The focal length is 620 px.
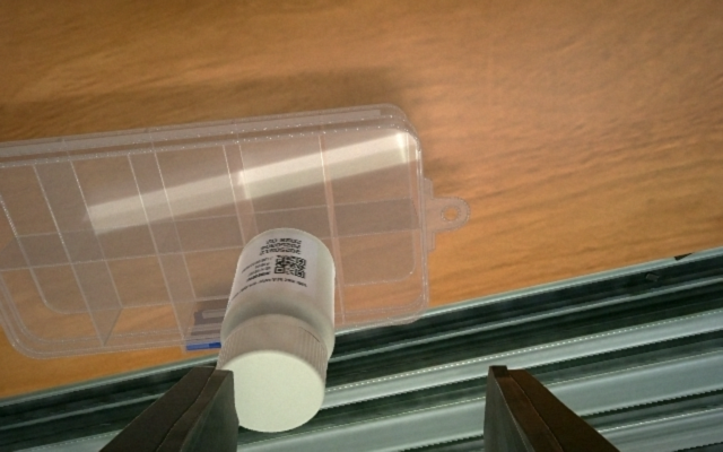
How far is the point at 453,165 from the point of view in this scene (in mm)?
188

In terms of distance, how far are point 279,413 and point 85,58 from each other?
4.27 inches

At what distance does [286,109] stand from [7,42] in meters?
0.075

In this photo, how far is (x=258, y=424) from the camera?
0.138 metres

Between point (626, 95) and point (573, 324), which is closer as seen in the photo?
point (626, 95)

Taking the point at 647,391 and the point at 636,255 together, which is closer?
the point at 636,255

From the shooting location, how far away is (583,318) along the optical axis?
0.755ft

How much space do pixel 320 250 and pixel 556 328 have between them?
11.0cm

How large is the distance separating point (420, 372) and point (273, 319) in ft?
0.338

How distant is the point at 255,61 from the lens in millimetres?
171

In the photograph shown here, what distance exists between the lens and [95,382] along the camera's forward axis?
23.7 cm

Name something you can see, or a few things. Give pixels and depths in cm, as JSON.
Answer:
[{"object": "small white pill bottle", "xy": [279, 280], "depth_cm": 14.8}]

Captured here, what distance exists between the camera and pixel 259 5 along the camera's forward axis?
6.44 inches

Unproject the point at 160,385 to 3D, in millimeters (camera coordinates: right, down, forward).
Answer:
(-81, 64, 250)

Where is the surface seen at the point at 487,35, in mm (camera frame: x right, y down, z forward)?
(34, -52, 170)

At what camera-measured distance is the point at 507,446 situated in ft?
0.268

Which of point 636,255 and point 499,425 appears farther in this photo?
point 636,255

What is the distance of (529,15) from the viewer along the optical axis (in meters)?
0.167
